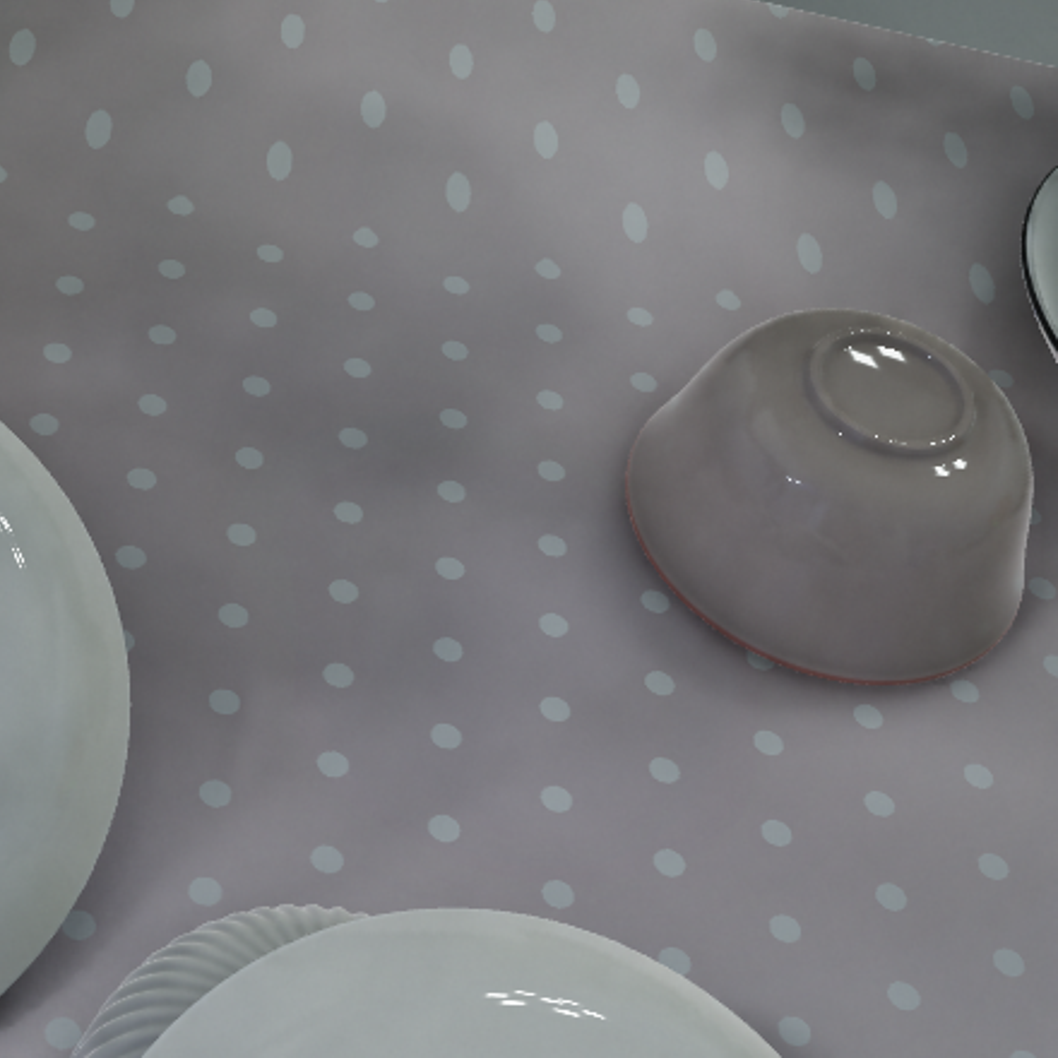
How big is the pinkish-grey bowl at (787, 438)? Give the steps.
Physical span ≈ 11.8 cm
Edges: (709, 363), (992, 646)
Span in pixels = sqrt((992 - 709)^2 + (646 - 363)^2) = 400 px
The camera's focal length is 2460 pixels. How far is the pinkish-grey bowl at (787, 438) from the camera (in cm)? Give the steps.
Distance from the camera = focal length * physical span / span in pixels = 2460 * 11.8 / 400 = 72.6 cm
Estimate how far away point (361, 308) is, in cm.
78.9
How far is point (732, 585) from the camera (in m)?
0.71
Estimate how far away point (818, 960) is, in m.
0.65
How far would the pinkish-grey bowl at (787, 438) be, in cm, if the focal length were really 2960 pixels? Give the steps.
Distance from the camera = focal length * physical span / span in pixels = 2960 * 11.8 / 400 = 87.3 cm
